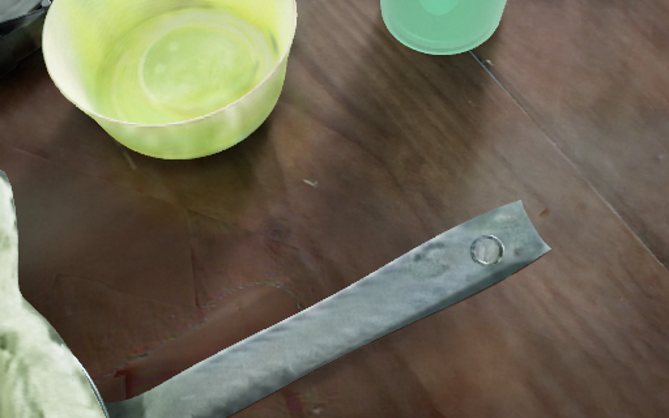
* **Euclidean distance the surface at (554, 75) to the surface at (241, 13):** 16.7 cm
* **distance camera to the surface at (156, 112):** 40.7 cm
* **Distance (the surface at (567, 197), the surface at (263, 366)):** 18.2 cm
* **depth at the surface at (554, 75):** 41.0 cm
